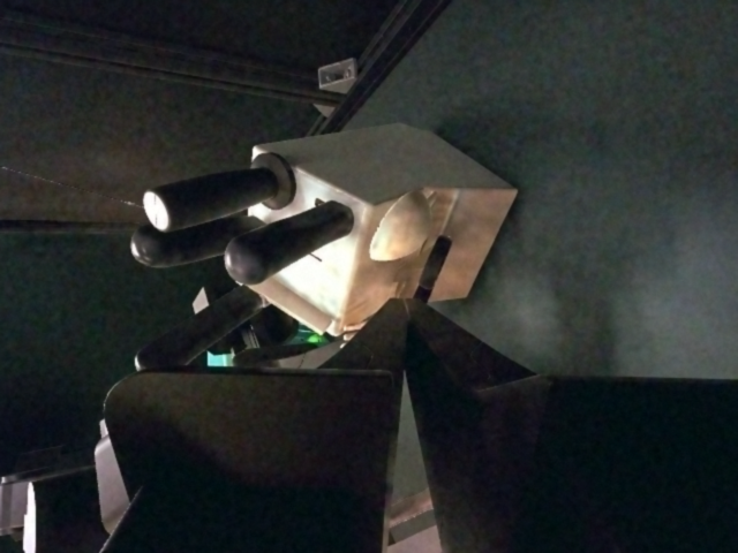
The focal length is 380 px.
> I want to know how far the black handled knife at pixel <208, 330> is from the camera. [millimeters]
It's about 160 millimeters away.
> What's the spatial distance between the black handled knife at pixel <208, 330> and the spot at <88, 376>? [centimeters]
83.6 centimeters
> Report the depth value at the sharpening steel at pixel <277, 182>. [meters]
0.157 meters, roughly.
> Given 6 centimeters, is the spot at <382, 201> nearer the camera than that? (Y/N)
N
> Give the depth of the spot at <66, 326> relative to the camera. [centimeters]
74.5 centimeters.
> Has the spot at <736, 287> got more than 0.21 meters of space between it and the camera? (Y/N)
N
